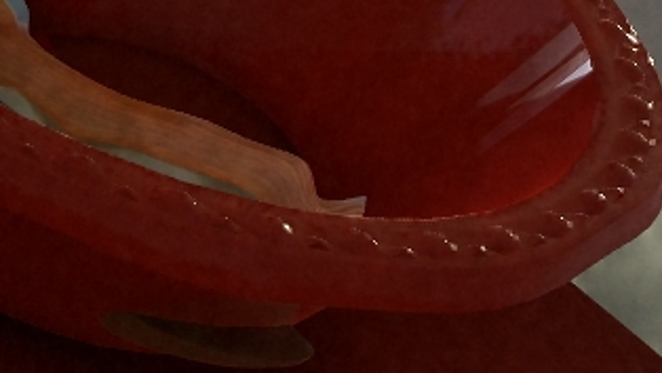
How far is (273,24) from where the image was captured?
0.897ft

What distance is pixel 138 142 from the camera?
0.236 meters

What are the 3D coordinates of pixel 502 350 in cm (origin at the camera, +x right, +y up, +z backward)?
(2.7, -2.6, -25.2)

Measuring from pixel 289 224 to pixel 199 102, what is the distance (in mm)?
103

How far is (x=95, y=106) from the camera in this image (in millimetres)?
242

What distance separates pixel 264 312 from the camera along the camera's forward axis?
0.205 m

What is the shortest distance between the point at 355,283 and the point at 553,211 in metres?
0.035

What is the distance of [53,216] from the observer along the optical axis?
0.160 meters

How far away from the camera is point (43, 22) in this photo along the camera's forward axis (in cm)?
26.9

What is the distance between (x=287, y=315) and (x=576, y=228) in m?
0.042

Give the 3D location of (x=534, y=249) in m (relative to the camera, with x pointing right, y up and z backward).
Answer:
(0.024, -0.007, -0.185)

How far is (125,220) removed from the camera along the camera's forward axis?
16.0cm

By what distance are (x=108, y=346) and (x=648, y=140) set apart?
7.9cm

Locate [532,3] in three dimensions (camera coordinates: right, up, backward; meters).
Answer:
(0.032, 0.029, -0.250)

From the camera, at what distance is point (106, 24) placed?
274 millimetres

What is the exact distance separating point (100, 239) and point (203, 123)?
8.5cm

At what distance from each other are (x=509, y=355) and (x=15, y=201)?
0.114 meters

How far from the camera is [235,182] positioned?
230 millimetres
